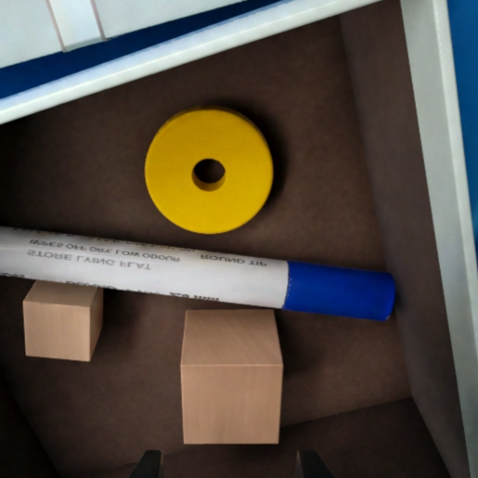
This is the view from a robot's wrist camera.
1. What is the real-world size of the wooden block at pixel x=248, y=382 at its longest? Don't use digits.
Four centimetres.
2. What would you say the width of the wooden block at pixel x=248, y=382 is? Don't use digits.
Three centimetres.
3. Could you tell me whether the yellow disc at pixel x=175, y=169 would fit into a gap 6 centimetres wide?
Yes.
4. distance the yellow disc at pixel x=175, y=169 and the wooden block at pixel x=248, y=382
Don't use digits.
Six centimetres.
